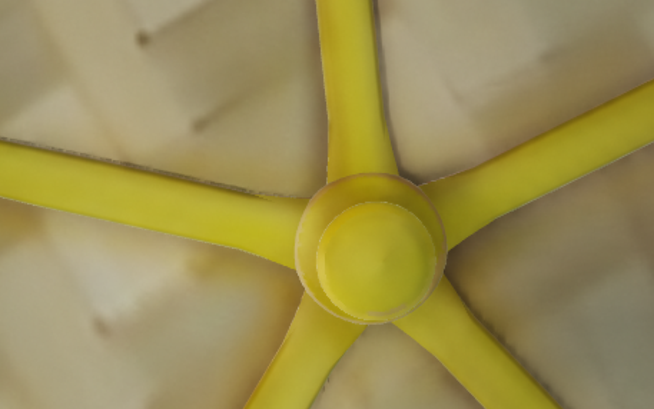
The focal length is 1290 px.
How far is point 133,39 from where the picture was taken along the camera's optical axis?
16.2 cm

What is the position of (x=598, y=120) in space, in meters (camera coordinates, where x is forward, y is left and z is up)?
(0.160, -0.034, 0.010)

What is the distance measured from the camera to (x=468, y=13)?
0.525 feet

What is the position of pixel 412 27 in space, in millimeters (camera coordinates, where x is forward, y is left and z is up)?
(159, -11, 22)

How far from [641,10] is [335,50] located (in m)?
0.039

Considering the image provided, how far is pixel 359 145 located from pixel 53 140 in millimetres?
39

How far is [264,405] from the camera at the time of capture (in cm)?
16.2

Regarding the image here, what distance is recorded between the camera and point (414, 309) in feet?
0.519

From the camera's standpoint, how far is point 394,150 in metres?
0.159

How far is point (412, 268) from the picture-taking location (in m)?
0.145

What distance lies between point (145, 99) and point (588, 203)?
57 mm

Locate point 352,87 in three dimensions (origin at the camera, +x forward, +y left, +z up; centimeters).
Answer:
(15.7, -0.3, 1.4)

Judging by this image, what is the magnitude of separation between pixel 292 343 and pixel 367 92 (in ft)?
0.106

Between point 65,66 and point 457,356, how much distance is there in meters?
0.061

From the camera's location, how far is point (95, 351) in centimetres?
16.5

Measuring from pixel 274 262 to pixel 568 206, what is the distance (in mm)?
38

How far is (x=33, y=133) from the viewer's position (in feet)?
0.537

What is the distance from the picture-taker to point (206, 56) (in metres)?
0.160
